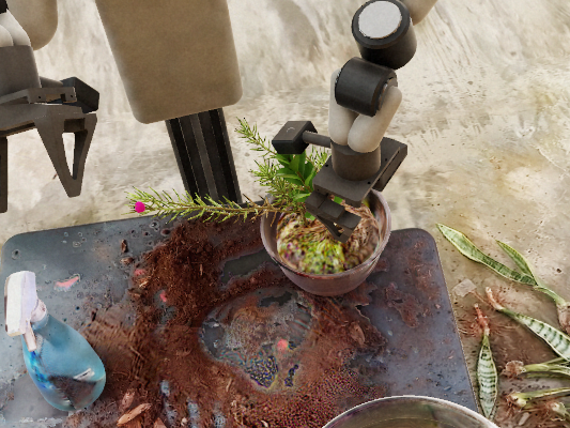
The photo places the snake plant at (x=558, y=408) at a depth of 6 feet.
The spot at (x=81, y=207) sits 7 feet from the camera.
The additional distance from the camera to the spot at (x=272, y=61), beyond the spot at (x=495, y=190), is 1 foot.
